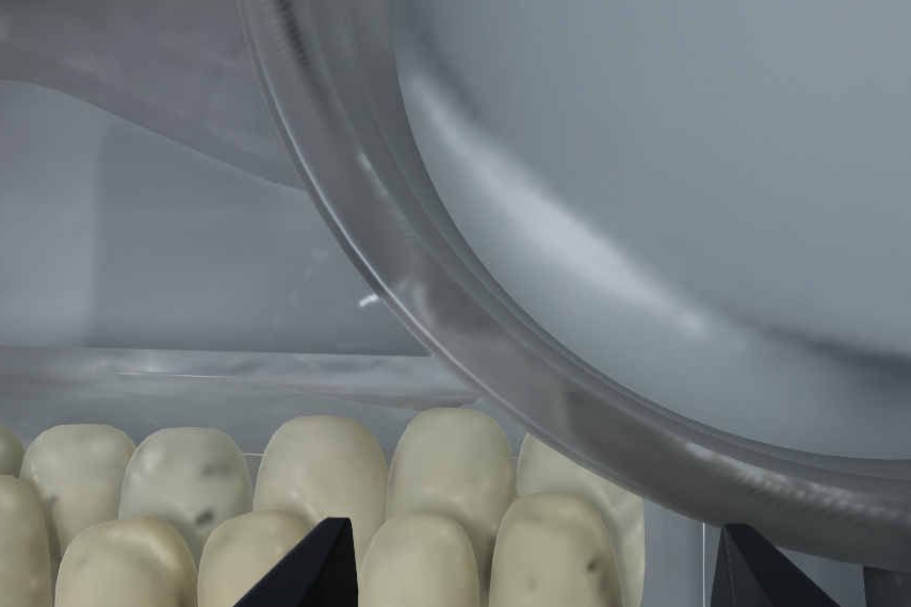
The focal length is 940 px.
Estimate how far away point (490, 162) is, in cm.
19.9
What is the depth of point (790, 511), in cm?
14.0
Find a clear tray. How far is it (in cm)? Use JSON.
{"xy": [377, 374], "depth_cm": 24.2}
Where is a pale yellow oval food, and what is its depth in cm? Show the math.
Position in the image: (543, 583)
Opposite edges: (489, 599), (623, 599)
Size in the image = 623 - 489 = 134 px
Physical size ≈ 3.0 cm
Distance = focal length · physical size / size in the image = 940 · 3.0 / 134 = 21.0 cm
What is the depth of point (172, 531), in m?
0.217
